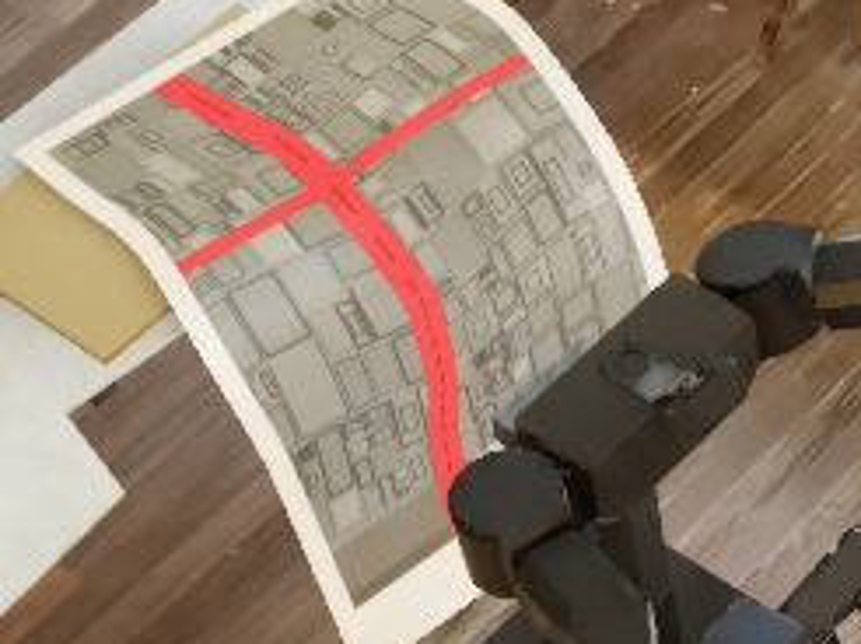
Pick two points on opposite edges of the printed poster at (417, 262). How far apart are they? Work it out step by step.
Real span ≈ 60.4 cm
Edges: (224, 391), (608, 136)
Span in pixels = √((608 − 224)² + (391 − 136)²) = 461 px
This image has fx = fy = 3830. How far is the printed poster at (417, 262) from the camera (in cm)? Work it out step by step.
Distance = focal length × real span ÷ span in pixels = 3830 × 60.4 ÷ 461 = 501.8 cm
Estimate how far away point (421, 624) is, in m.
5.126
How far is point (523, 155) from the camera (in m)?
4.900
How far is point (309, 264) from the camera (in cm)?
477.4
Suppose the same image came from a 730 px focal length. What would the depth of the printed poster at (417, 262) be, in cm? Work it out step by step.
Distance = focal length × real span ÷ span in pixels = 730 × 60.4 ÷ 461 = 95.6 cm
